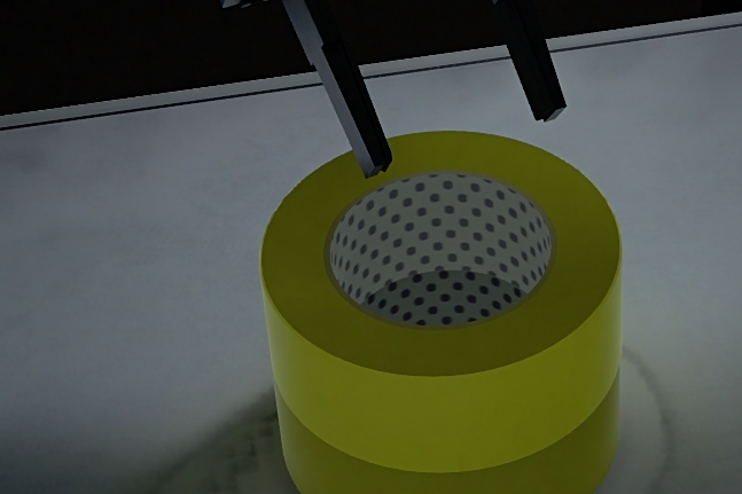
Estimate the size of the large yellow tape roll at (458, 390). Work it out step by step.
Physical span: about 12.1 cm
Edges: (264, 302), (622, 302)
Span in pixels = 622 - 264 = 358 px
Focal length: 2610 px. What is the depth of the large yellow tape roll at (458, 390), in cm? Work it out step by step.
Distance from the camera = focal length * physical span / span in pixels = 2610 * 12.1 / 358 = 88.2 cm
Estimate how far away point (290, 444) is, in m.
0.93
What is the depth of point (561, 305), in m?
0.87
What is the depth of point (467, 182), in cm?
92.4
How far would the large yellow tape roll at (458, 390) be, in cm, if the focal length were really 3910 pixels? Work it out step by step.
Distance from the camera = focal length * physical span / span in pixels = 3910 * 12.1 / 358 = 132.2 cm
